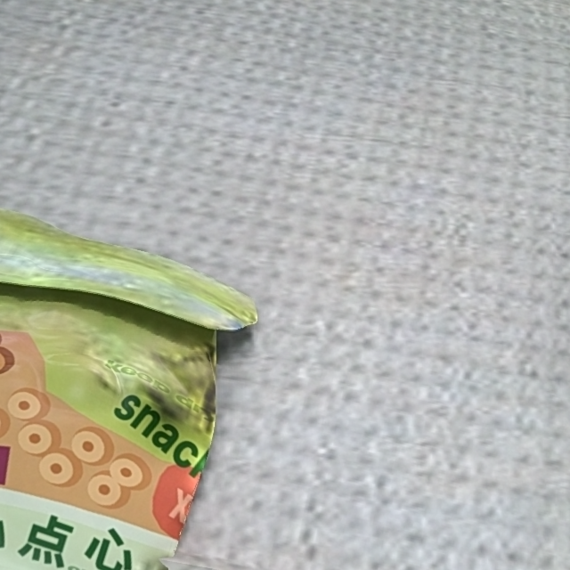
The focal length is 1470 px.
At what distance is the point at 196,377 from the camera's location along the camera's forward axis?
37.7 centimetres

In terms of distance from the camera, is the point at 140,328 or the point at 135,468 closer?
the point at 135,468

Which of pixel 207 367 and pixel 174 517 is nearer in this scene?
pixel 174 517

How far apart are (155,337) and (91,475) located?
0.051 metres

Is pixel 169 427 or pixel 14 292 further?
pixel 14 292

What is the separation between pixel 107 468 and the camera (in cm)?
34.5

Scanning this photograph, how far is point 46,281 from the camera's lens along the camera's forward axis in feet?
1.235

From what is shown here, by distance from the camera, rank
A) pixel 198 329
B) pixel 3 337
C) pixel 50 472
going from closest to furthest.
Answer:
pixel 50 472 → pixel 3 337 → pixel 198 329

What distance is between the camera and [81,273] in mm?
381

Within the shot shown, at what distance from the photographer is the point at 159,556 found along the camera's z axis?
337 mm

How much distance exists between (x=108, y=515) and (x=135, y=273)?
0.242ft

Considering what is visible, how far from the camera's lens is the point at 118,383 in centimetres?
36.2

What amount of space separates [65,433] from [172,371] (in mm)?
38

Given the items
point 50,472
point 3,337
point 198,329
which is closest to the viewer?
point 50,472

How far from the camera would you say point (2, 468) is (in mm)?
338

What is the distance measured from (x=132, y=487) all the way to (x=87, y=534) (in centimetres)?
1.7

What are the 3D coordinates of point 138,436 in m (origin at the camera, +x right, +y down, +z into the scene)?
(-0.035, 0.036, 0.353)

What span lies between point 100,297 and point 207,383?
3.9cm

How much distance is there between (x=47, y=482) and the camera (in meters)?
0.339

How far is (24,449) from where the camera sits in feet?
1.123

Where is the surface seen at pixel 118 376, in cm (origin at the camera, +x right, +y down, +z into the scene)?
(-4.1, 2.3, 36.4)

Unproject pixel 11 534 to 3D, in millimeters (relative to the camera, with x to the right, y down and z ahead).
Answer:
(-61, 56, 330)
